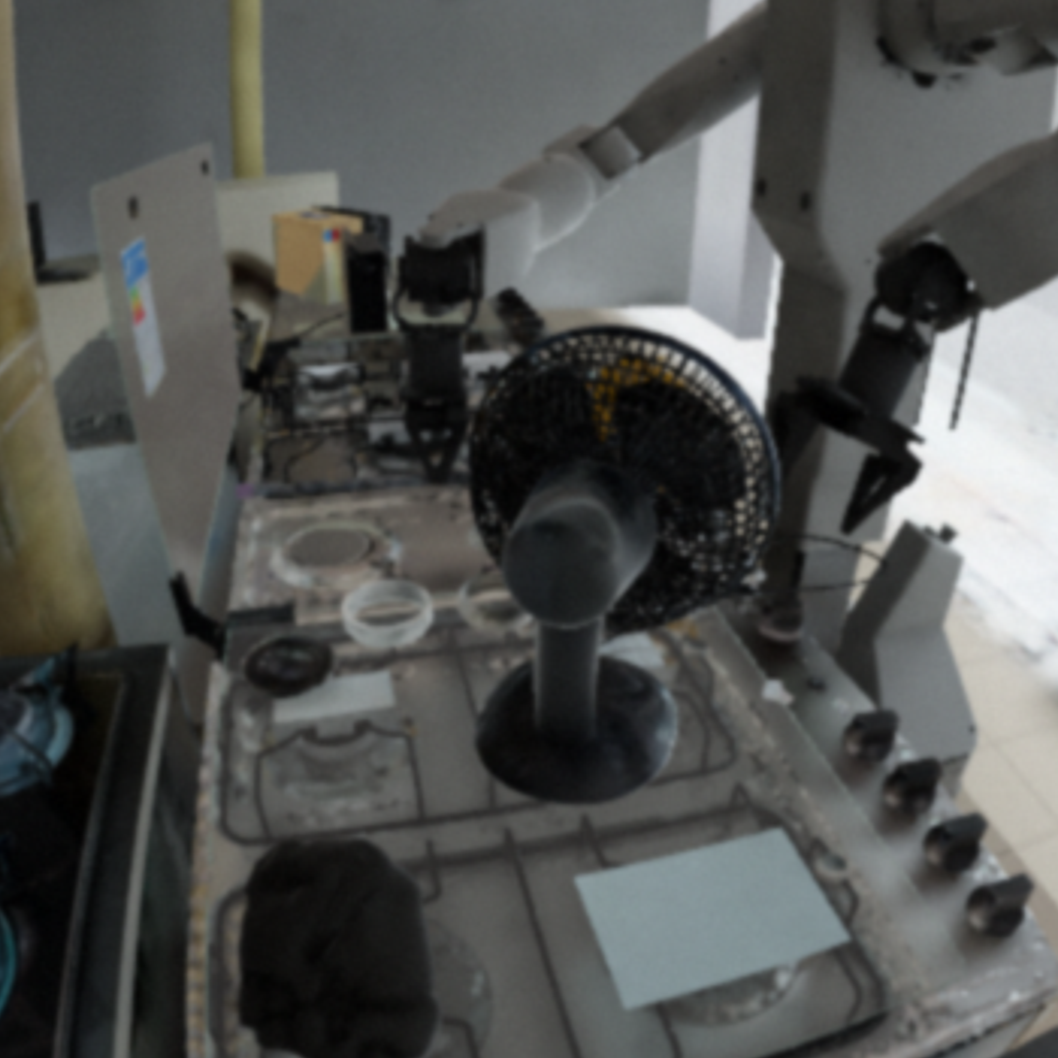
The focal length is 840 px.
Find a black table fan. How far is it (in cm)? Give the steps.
Pixel: (593, 726)
Edge pixels: (624, 326), (624, 797)
Span in pixels = 797 - 326 = 471 px
True span ≈ 28.8 cm
Depth = focal length · true span / span in pixels = 840 · 28.8 / 471 = 51.4 cm
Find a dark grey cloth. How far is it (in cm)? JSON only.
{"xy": [343, 989], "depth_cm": 35.1}
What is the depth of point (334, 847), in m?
0.44
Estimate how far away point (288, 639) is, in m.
0.63
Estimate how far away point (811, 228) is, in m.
0.95
